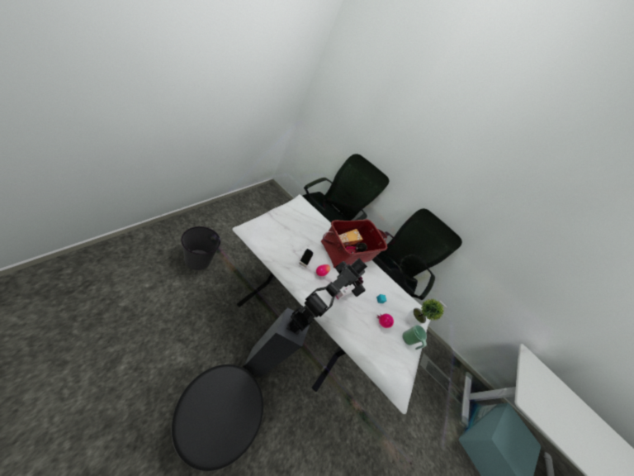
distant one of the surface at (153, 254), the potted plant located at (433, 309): the surface at (153, 254)
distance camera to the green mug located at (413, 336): 1.3 metres
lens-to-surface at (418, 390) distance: 2.1 metres
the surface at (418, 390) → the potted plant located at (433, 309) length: 1.2 metres
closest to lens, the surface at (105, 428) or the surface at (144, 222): the surface at (105, 428)
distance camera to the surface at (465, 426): 2.0 metres
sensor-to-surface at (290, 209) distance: 1.7 metres
